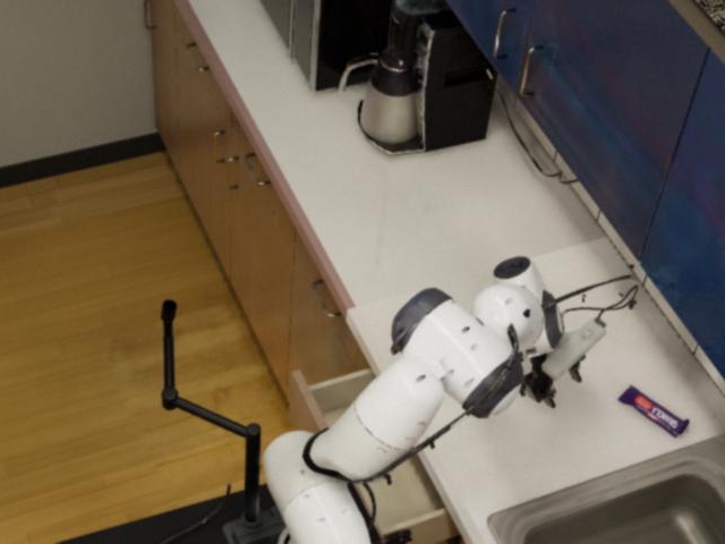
What's the distance between the low cabinet door @ (209,147) and the spot at (493,155)? 0.89 meters
What's the distance between the purple granola bar @ (679,427) and the spot at (562,286)? 0.42 meters
What's the distance between the spot at (402,90) and the coffee carafe @ (386,108)? 0.06 meters
